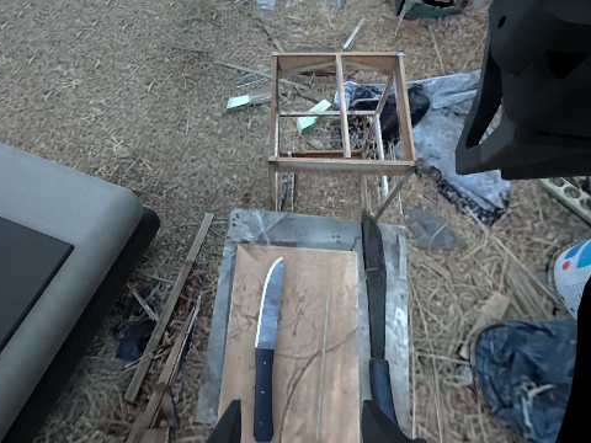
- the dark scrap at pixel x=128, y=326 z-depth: 63 centimeters
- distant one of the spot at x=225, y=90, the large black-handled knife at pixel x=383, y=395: the spot at x=225, y=90
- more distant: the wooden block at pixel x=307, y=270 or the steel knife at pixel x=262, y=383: the wooden block
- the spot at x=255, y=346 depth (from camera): 46 centimeters
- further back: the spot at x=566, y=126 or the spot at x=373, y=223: the spot at x=373, y=223
